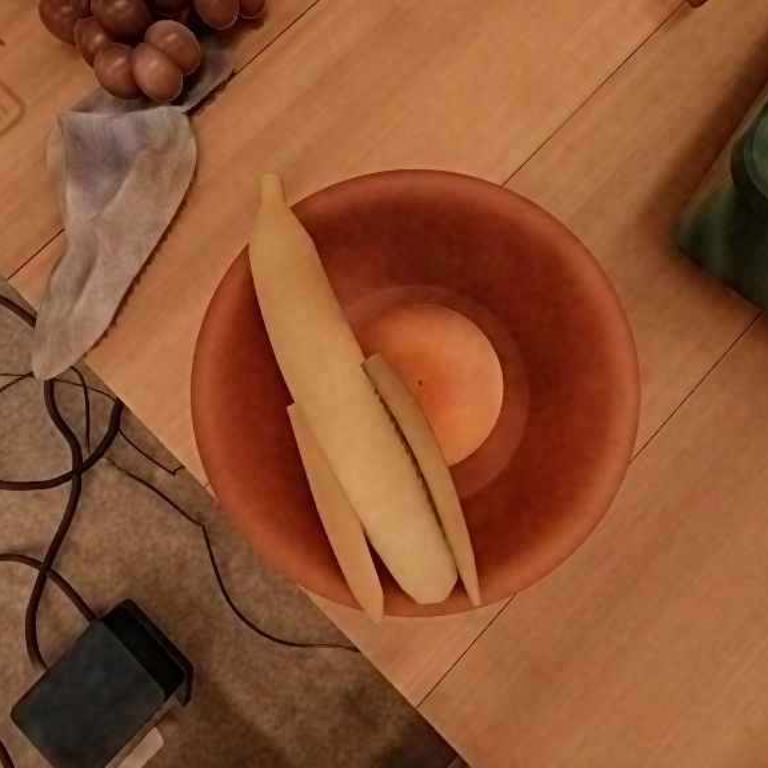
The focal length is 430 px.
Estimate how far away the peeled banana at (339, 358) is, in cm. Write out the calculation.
Real size ≈ 15.4 cm
Endpoints: (278, 176), (421, 603)
Size in the image = √((421 − 278)² + (603 − 176)²) = 450 px
Depth = focal length × real size / size in the image = 430 × 15.4 / 450 = 14.7 cm
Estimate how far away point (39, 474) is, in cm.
65.2
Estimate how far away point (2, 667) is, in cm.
62.3
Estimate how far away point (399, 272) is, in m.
0.22
